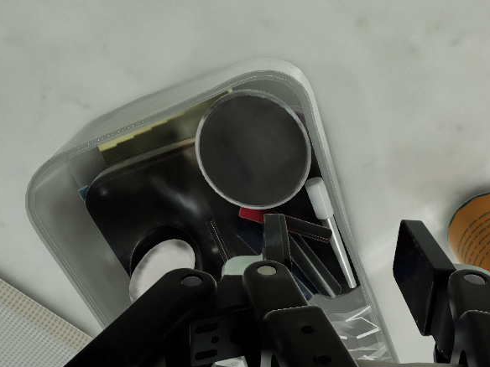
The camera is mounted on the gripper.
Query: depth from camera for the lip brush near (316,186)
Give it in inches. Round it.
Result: 10 in
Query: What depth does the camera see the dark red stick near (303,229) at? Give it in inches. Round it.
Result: 10 in
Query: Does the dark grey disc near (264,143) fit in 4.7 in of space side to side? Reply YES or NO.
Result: YES
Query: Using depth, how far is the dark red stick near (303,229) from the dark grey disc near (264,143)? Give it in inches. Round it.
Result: 2 in
